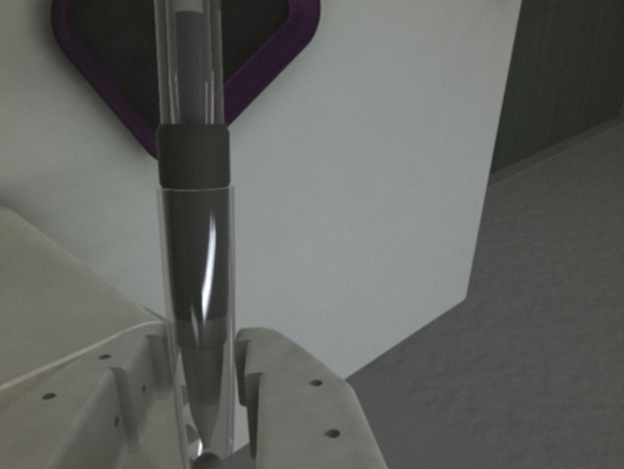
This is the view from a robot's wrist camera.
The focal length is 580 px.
Input: please estimate depth for the pen at pixel (200, 167)
Give it in centimetres. Tell me briefly.
Output: 7.8 cm from the camera.
Input: How far into the scene is the surface at (391, 113), counting from the camera, in centimetres? Tell me briefly.
Output: Depth: 36.5 cm.
Input: what's the gap in depth from the surface at (268, 391) to the surface at (247, 286)
Give it in centimetres. Tell me briefly.
Output: 26.3 cm, approximately.
